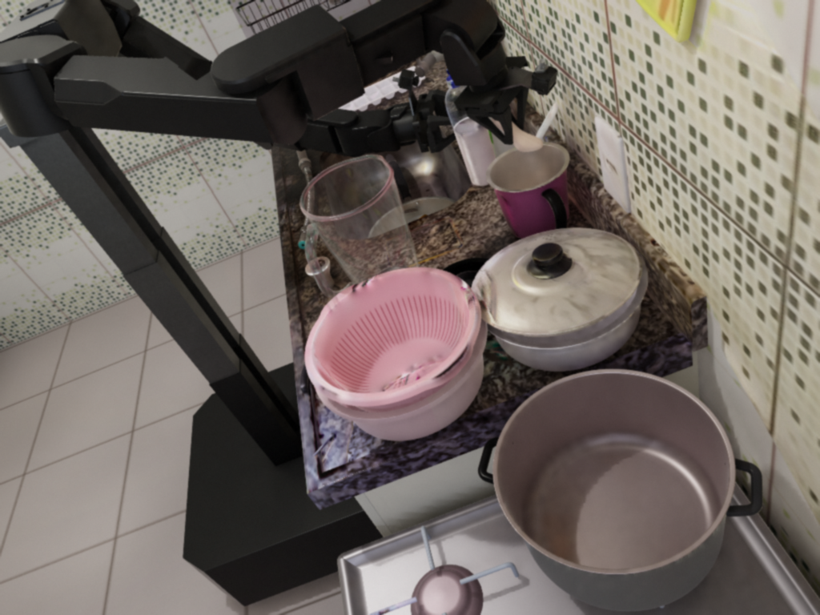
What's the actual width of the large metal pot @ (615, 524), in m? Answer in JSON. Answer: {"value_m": 0.239}
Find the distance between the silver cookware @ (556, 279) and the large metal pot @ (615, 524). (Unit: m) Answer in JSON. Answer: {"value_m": 0.293}
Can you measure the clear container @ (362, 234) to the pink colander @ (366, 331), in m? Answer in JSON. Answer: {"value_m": 0.142}
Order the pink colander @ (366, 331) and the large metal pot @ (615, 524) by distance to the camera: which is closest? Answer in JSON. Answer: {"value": "large metal pot"}
